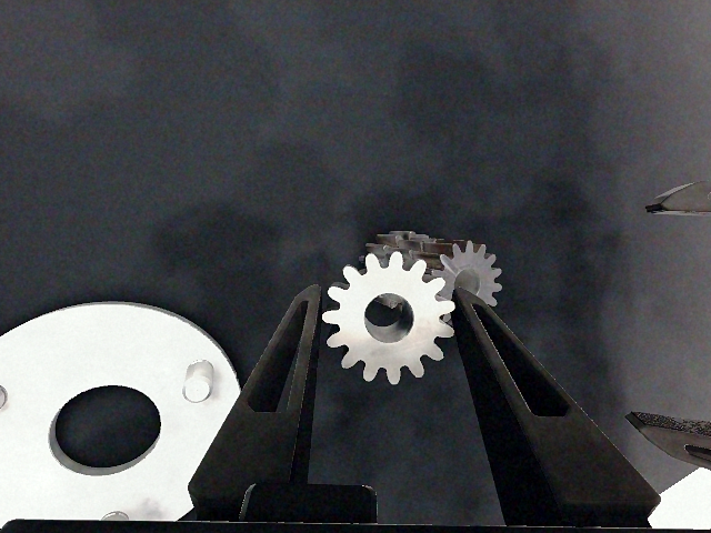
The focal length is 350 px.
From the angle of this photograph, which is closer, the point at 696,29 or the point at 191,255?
the point at 191,255

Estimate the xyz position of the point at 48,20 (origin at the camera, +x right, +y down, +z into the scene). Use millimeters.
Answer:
(-146, -117, 168)

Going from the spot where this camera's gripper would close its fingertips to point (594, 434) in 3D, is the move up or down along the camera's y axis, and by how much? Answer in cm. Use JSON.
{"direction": "down", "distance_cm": 2.1}

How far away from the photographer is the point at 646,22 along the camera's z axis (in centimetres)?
30.8

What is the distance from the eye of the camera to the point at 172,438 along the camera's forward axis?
0.199 meters

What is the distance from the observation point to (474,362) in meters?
0.095

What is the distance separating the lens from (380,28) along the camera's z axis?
22.5 centimetres

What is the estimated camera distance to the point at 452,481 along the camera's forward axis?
28.4 centimetres

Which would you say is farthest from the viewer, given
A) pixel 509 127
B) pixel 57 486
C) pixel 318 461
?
pixel 509 127

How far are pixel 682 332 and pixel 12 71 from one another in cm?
57.3

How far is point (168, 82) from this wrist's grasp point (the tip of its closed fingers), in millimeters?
168

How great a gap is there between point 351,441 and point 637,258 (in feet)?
1.029

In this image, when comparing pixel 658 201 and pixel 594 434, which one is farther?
pixel 658 201

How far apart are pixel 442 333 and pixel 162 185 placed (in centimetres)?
16.8

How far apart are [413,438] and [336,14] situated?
0.961 ft

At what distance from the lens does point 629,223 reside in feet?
1.073

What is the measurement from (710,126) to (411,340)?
45.0 cm

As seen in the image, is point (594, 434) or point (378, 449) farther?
point (378, 449)

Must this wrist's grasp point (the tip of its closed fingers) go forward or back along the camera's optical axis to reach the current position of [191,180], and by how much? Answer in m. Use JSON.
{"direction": "forward", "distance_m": 0.075}

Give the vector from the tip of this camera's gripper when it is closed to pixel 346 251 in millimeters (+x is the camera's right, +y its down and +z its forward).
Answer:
(-16, -21, 112)

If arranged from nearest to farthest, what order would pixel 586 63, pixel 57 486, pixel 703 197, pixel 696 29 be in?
1. pixel 703 197
2. pixel 57 486
3. pixel 586 63
4. pixel 696 29

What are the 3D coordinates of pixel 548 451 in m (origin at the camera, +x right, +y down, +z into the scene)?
(0.035, 0.033, 0.063)

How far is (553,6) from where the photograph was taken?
10.67 inches

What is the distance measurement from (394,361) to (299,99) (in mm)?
171

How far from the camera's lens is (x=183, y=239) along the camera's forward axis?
0.198m

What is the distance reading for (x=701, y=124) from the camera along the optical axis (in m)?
0.350

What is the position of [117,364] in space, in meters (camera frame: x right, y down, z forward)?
(-0.125, 0.052, 0.185)
